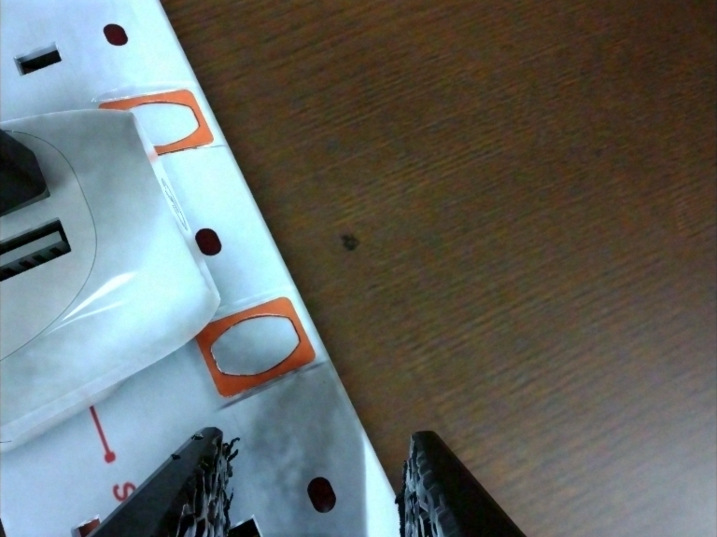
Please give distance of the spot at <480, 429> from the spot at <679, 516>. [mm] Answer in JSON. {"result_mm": 47}
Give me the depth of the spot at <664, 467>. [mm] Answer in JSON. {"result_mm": 135}
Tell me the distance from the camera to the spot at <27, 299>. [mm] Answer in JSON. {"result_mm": 82}
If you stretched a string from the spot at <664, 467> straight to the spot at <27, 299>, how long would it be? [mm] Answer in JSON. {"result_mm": 133}
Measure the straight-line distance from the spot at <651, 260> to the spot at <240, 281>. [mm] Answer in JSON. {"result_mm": 101}
